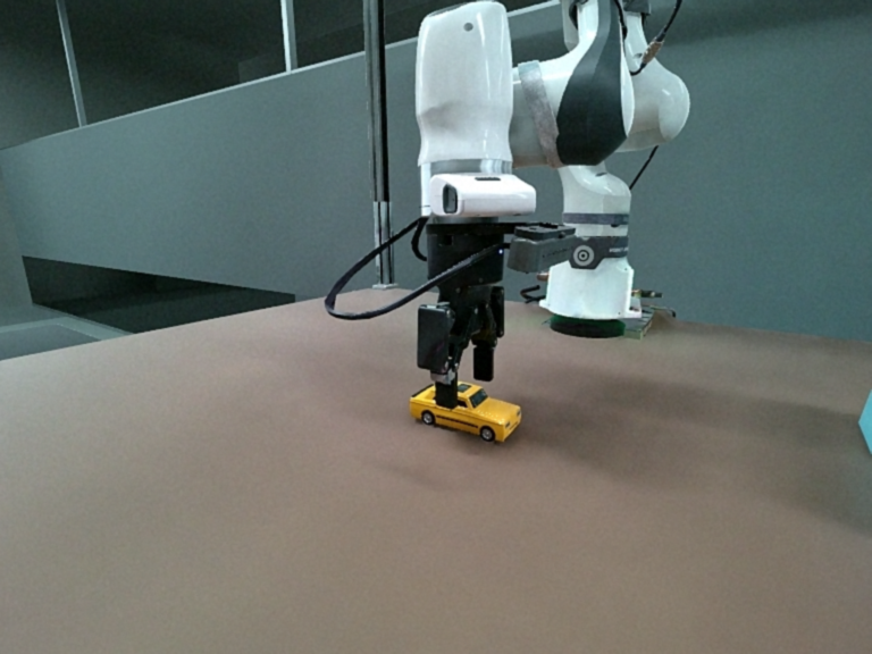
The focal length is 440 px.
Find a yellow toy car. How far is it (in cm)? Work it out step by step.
Location: (481, 411)
Opposite edges: (460, 429), (472, 384)
Apparent size = √((472 - 460)² + (429 - 384)²) = 47 px
Real size ≈ 4.8 cm
Distance = focal length × real size / apparent size = 440 × 4.8 / 47 = 44.9 cm
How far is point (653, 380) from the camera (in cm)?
58.3
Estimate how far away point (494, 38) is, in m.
0.357
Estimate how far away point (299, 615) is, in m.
0.243
